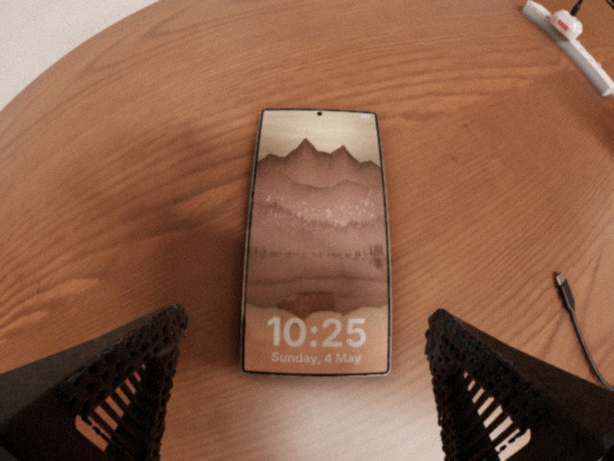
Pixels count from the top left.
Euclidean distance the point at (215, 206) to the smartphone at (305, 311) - 8.3 centimeters
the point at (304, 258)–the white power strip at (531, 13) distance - 54.4 centimeters
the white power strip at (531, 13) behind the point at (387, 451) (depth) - 14.1 centimeters
